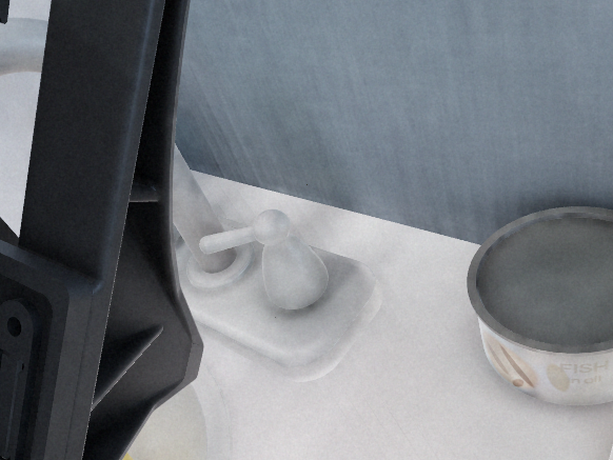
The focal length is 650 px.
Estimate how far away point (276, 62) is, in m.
0.283
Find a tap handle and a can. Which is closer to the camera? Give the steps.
Tap handle: at (292, 279), depth: about 26.7 cm
Can: at (572, 321), depth: about 20.2 cm
Comparison: 20.2 < 26.7
Closer: can
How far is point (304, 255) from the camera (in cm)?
26.7
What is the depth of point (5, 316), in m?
0.108
